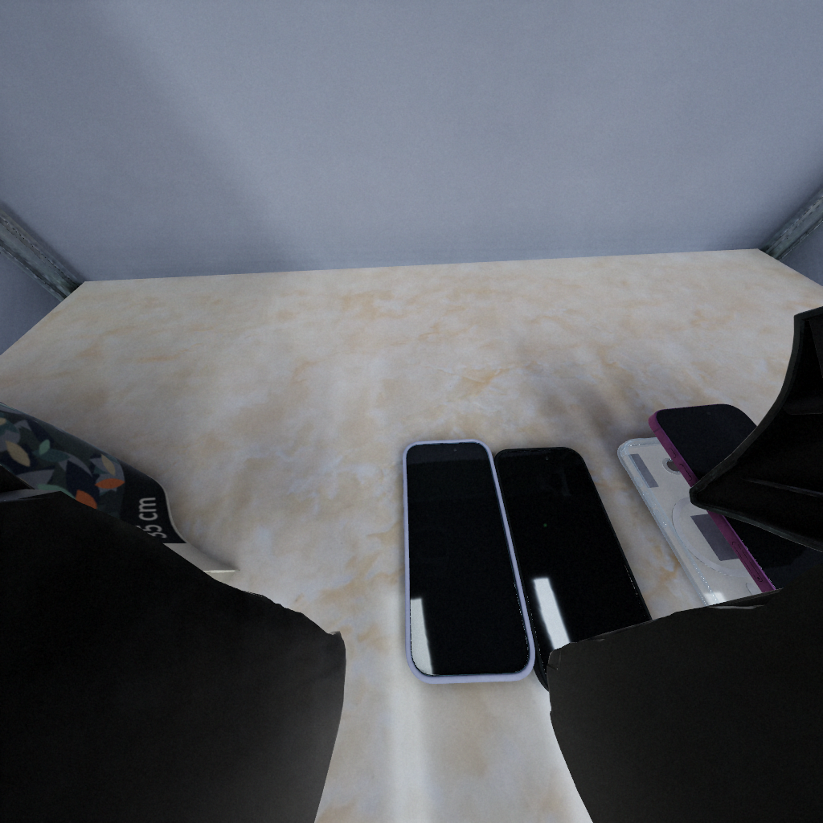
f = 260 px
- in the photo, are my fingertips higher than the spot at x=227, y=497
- No.
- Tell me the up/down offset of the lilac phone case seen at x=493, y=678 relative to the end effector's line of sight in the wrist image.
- The lilac phone case seen at x=493, y=678 is 9 cm down.
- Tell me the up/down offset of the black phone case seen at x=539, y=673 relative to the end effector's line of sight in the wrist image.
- The black phone case seen at x=539, y=673 is 9 cm down.
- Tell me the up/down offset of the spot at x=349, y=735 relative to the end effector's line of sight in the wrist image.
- The spot at x=349, y=735 is 12 cm down.
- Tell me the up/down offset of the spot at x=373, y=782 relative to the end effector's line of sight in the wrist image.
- The spot at x=373, y=782 is 14 cm down.
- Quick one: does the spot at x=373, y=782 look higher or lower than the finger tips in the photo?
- In the photo, the spot at x=373, y=782 appears lower than the finger tips.
